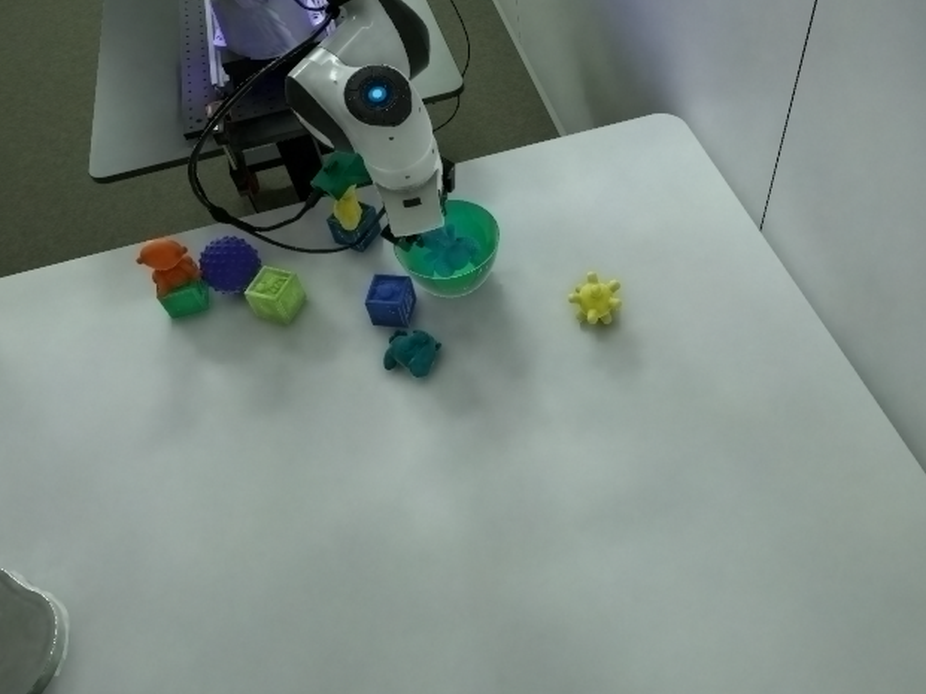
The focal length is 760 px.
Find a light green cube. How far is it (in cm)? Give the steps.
Position in the image: (285, 288)
Opposite edges: (253, 279), (298, 309)
Apparent size = √((298 - 253)² + (309 - 279)²) = 54 px
Actual size ≈ 7.5 cm
Depth = focal length × actual size / apparent size = 760 × 7.5 / 54 = 105.6 cm
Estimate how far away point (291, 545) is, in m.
0.888
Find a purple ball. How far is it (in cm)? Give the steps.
Position in the image: (240, 263)
Opposite edges: (211, 286), (246, 241)
Apparent size = √((246 - 211)² + (286 - 241)²) = 57 px
Actual size ≈ 8.1 cm
Depth = focal length × actual size / apparent size = 760 × 8.1 / 57 = 108.0 cm
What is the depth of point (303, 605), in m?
0.844
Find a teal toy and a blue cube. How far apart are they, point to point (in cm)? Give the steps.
Teal toy: at (416, 355), depth ≈ 99.6 cm
Blue cube: at (383, 305), depth ≈ 104.2 cm
Offset in the image plane ≈ 8.3 cm
Depth offset = 104.2 - 99.6 = 4.6 cm
Total distance = √(offset in the image plane² + depth offset²) = √(8.3² + 4.6²) = 9.5 cm
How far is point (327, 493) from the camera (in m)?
0.927
